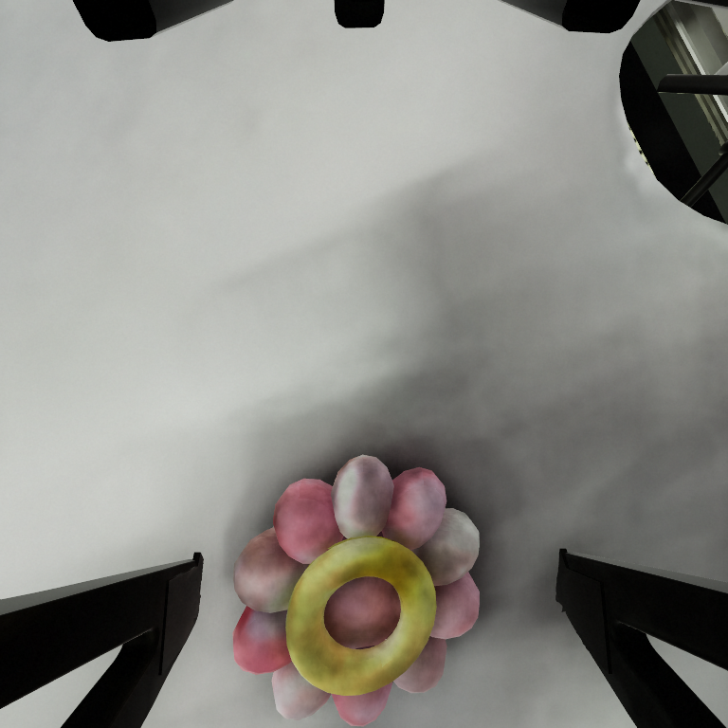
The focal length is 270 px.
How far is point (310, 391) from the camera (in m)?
0.084
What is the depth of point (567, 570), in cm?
6.6
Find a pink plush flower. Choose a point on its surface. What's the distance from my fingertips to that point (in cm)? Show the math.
Where the fingertips would meet: at (380, 587), depth ≈ 6.8 cm
Pink plush flower: at (373, 537), depth ≈ 6.3 cm
Forward = object depth - fingertip depth = 6.3 - 6.8 = -0.5 cm
Right of the fingertips ≈ -0.2 cm
Down from the fingertips ≈ -1.6 cm
Straight-line distance = sqrt(forward^2 + right^2 + down^2) = sqrt((-0.5)^2 + (-0.2)^2 + (-1.6)^2) = 1.7 cm
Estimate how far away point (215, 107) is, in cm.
8.9
